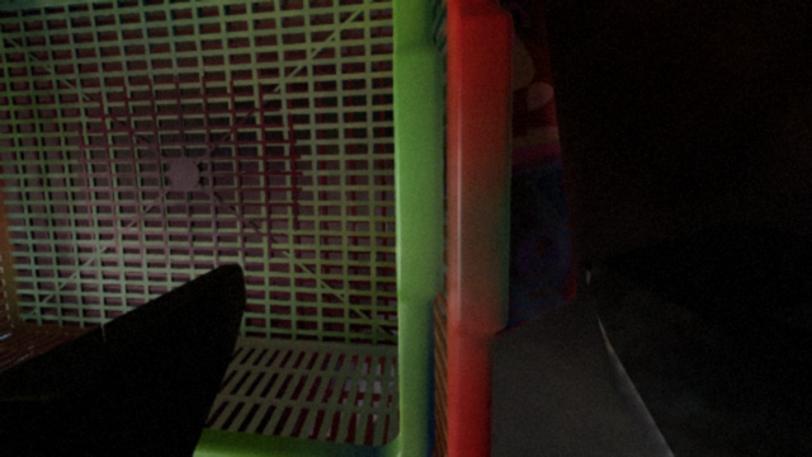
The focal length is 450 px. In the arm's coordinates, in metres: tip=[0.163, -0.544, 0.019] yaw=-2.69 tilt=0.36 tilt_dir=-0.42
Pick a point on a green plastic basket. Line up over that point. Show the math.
Green plastic basket: pixel (409, 48)
Where the gripper would land: (436, 254)
Offset right in the picture ≈ -0.009 m
Offset up in the picture ≈ 0.064 m
Picture right, in the arm's axes = (cos(yaw), sin(yaw)) = (cos(-2.69), sin(-2.69)) = (-0.900, -0.436)
Picture up, in the arm's axes = (-sin(yaw), cos(yaw)) = (0.436, -0.900)
Move = offset right · picture right + offset up · picture up = -0.009 · (-0.900, -0.436) + 0.064 · (0.436, -0.900) = (0.036, -0.054) m
Target = tip + move = (0.163, -0.544) + (0.036, -0.054) = (0.199, -0.598) m
Distance to move = √(0.036² + (-0.054)²) = 0.065 m
Lined up to begin with (within 0.02 m)? 0.065 ≥ 0.02, so no
